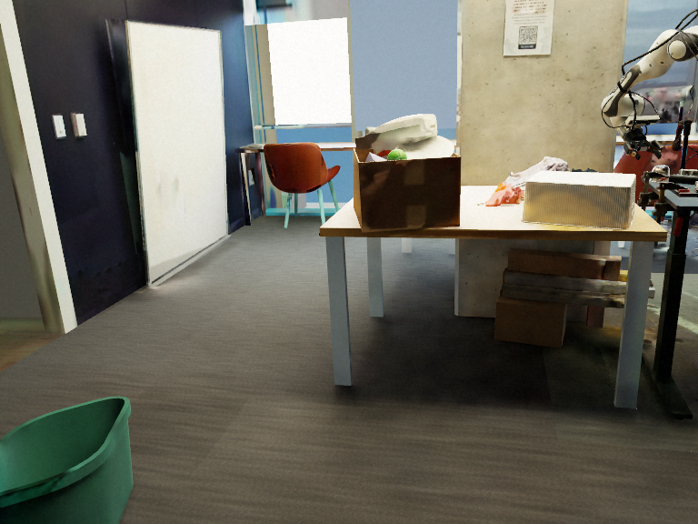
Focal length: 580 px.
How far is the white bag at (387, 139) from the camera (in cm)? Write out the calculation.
Actual size ≈ 34.5 cm
Opposite edges: (356, 149), (436, 125)
Size in pixels = √((436 - 356)² + (149 - 125)²) = 84 px
Depth = focal length × actual size / size in pixels = 580 × 34.5 / 84 = 238.2 cm
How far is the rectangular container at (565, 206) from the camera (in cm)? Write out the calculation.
Actual size ≈ 38.9 cm
Opposite edges: (524, 197), (635, 202)
Size in pixels = √((635 - 524)² + (202 - 197)²) = 111 px
Depth = focal length × actual size / size in pixels = 580 × 38.9 / 111 = 203.3 cm
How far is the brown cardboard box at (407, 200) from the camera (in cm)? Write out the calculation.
Actual size ≈ 26.2 cm
Opposite edges: (407, 159), (407, 229)
Size in pixels = 229 - 159 = 70 px
Depth = focal length × actual size / size in pixels = 580 × 26.2 / 70 = 217.1 cm
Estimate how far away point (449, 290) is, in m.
3.633
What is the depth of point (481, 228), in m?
2.157
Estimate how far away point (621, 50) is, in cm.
267.5
